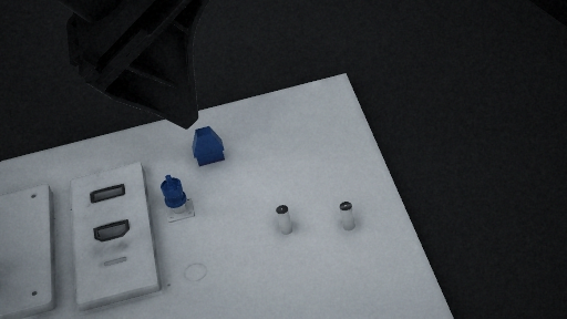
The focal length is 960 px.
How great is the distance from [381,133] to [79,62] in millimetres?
224

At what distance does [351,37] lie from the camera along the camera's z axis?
76.4 centimetres

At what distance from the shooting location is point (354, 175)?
0.637 meters

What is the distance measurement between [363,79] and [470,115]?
9.1 cm

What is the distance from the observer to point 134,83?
59.5 centimetres

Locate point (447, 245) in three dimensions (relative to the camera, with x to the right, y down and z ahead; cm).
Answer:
(10.0, 5.2, 58.7)

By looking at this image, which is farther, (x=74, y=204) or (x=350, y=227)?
(x=74, y=204)

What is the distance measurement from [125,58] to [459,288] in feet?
0.776

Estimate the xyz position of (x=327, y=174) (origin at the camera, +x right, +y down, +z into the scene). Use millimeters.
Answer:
(29, 10, 642)

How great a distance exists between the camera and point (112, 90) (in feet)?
1.905

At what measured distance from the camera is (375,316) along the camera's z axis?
548mm

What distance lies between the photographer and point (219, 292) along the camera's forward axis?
58.0 centimetres

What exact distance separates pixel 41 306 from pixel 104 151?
0.148 m

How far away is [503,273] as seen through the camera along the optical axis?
56.5cm

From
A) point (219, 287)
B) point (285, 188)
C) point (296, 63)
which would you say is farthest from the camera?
point (296, 63)

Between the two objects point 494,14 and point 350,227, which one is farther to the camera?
point 494,14

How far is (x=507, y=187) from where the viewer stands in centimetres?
61.5
